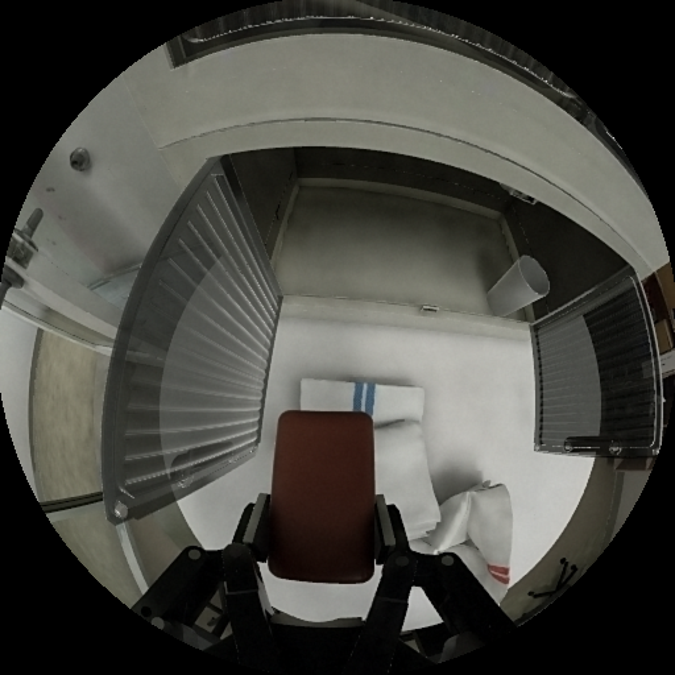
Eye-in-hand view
Q1. Give me the difference in range between the cup near (504, 301) and the reddish-brown box near (305, 492), the first being farther. Use inches. Roughly is fine.
A1. ~8 in.

Q2. how far away is the cup near (504, 301) from the reddish-brown box near (305, 492)
Use inches. Roughly is fine.
A2. ~14 in.

Q3. Where along the depth axis is the point at (434, 253), counting from the camera? Use inches. Roughly is fine.
A3. ~14 in.

